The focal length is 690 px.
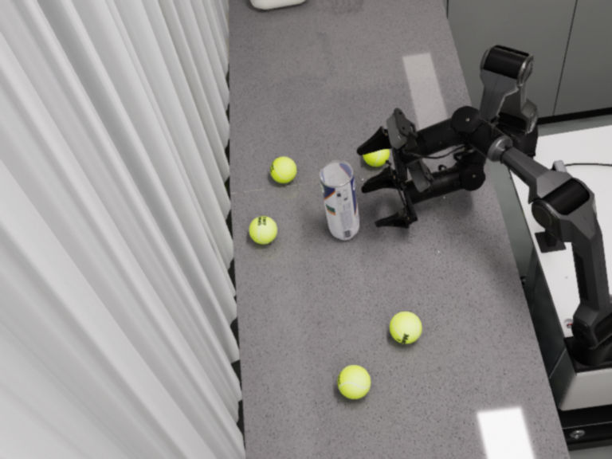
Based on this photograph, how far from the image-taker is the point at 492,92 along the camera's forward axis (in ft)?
4.871

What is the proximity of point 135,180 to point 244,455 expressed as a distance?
0.641 metres

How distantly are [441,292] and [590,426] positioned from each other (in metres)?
0.860

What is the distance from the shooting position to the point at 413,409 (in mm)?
1381

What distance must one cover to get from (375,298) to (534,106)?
24.69 inches

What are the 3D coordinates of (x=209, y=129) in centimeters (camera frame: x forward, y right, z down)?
(169.1, -23.4, -24.4)

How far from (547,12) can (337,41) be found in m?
0.818

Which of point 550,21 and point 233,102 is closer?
point 233,102

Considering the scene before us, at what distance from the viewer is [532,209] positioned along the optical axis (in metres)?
1.279

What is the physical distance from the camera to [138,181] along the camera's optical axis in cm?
101.8

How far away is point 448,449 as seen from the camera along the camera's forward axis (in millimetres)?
1326

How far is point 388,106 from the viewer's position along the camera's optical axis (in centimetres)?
189.3

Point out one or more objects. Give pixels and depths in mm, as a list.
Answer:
- tennis ball can (337, 209): 1540 mm
- yellow tennis ball (286, 167): 1731 mm

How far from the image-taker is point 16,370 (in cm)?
54.6

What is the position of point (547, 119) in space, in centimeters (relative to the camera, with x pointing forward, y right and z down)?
(288.5, 100.4, -46.0)

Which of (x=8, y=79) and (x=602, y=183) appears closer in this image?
(x=8, y=79)

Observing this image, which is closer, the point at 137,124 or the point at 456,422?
the point at 137,124

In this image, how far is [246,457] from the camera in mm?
1370
